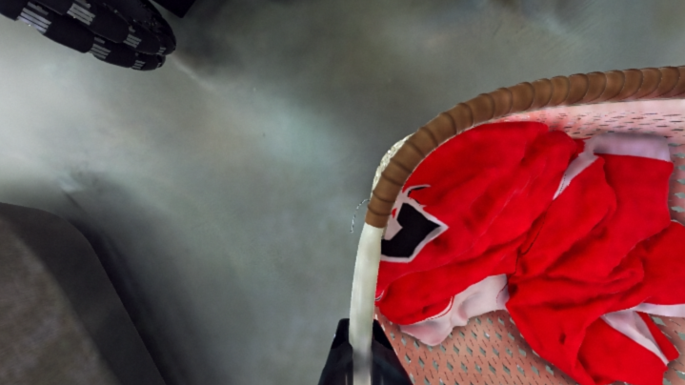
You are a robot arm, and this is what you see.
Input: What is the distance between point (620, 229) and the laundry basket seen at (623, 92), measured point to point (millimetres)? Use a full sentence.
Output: Between point (620, 229) and the laundry basket seen at (623, 92), the distance is 156 mm.
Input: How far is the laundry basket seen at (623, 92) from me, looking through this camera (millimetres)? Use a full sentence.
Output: The distance between the lens and the laundry basket seen at (623, 92) is 86 mm.
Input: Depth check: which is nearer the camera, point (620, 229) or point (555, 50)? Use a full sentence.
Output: Of the two, point (620, 229) and point (555, 50), the one nearest the camera is point (620, 229).
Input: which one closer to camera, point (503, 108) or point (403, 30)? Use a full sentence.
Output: When point (503, 108) and point (403, 30) are compared by distance to the camera, the closer is point (503, 108).
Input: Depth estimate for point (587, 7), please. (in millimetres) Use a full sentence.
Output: Seen from the camera, point (587, 7) lies at a depth of 277 mm.
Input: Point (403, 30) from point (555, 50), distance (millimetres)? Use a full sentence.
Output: The direct distance between point (403, 30) and point (555, 50) works out to 193 mm.
